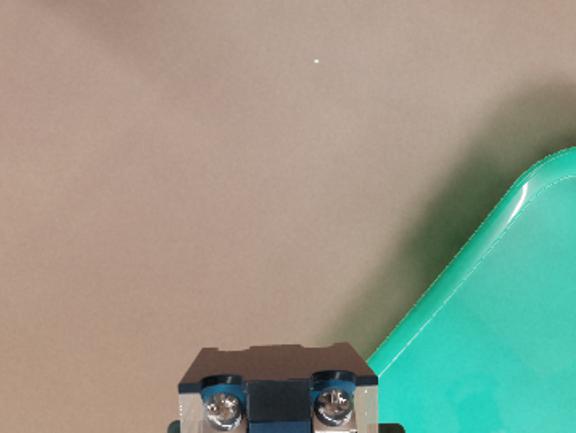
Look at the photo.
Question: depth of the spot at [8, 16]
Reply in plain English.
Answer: The scene depth at the spot at [8, 16] is 18.4 centimeters.

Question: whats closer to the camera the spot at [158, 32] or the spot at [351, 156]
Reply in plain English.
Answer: Depth-wise, of the spot at [158, 32] and the spot at [351, 156], the nearer is the spot at [158, 32].

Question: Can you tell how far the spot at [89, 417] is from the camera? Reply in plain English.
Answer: The spot at [89, 417] is at a depth of 31.3 centimeters.

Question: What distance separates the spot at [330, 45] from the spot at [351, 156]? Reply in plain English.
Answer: As the crow flies, the spot at [330, 45] to the spot at [351, 156] is 4.3 centimeters.

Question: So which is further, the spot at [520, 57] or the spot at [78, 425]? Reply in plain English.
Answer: Of the spot at [520, 57] and the spot at [78, 425], the camera is farther from the spot at [78, 425].

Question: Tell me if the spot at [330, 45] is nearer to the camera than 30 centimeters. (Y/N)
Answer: Y

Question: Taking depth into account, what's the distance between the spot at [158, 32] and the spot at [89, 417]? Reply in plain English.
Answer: Taking depth into account, the spot at [158, 32] and the spot at [89, 417] are 21.2 centimeters apart.

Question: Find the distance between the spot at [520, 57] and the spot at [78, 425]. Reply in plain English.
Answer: A string stretched from the spot at [520, 57] to the spot at [78, 425] would measure 27.8 centimeters.

